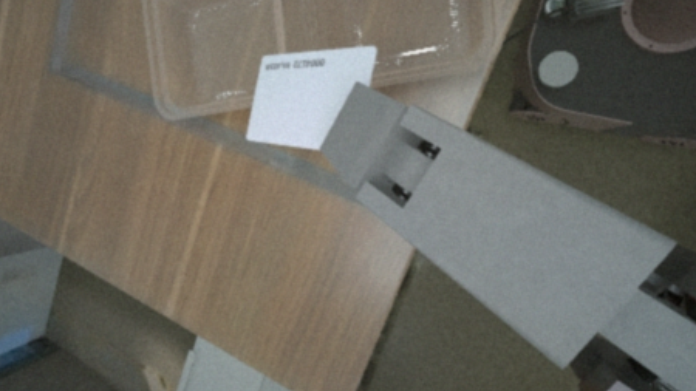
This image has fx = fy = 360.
Quick one: depth of the spot at [487, 244] in cm?
Answer:
Somewhere near 9.7 cm.
Check: the spot at [576, 153] nearer than 60 cm to camera?
Answer:
no
Report the depth value at the spot at [152, 187]. Answer in cm.
Answer:
The spot at [152, 187] sits about 39.3 cm away.
What's the depth of the spot at [133, 200] in this frame in cm?
Answer:
Around 40.1 cm.
Which is further into the scene, the spot at [529, 156] or the spot at [232, 295]?
Answer:
Looks like the spot at [529, 156].
the spot at [262, 204] further than 60 cm from cam
Answer:
no
